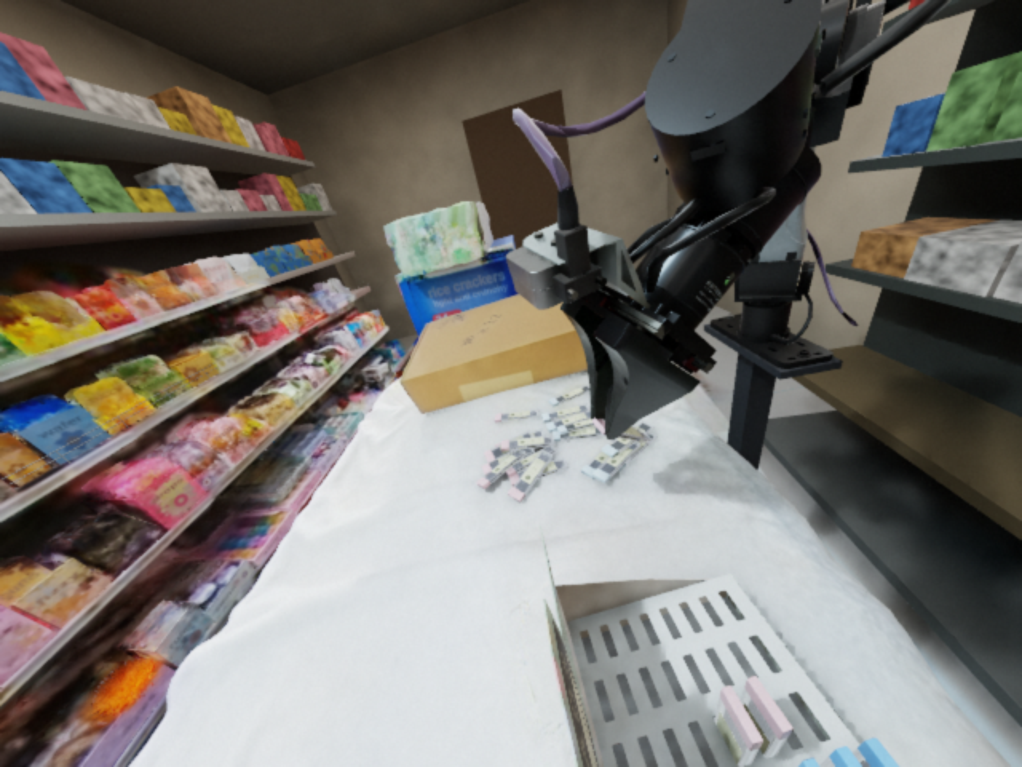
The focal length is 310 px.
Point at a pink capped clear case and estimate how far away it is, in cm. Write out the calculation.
Location: (526, 480)
Endpoints: (513, 498), (547, 452)
Apparent size = sqrt((547 - 513)^2 + (498 - 452)^2) = 57 px
Real size ≈ 7.3 cm
Depth = focal length * real size / apparent size = 310 * 7.3 / 57 = 39.7 cm
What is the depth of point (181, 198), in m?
1.284
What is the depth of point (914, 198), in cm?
96.6
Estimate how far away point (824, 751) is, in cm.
14.9
